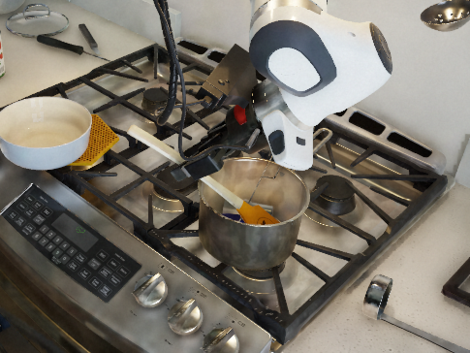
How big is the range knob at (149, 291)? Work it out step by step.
True size: about 5.3 cm
Edges: (137, 301), (164, 281)
Size in the image = sqrt((164 - 137)^2 + (301 - 281)^2) = 34 px
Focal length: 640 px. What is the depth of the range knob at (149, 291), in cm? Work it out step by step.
Distance from the camera = focal length * true size / size in the image = 640 * 5.3 / 34 = 99.8 cm
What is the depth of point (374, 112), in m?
1.354
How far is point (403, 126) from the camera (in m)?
1.318
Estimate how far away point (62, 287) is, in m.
1.020
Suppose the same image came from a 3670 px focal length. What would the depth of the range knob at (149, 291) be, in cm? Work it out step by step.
Distance from the camera = focal length * true size / size in the image = 3670 * 5.3 / 34 = 572.1 cm
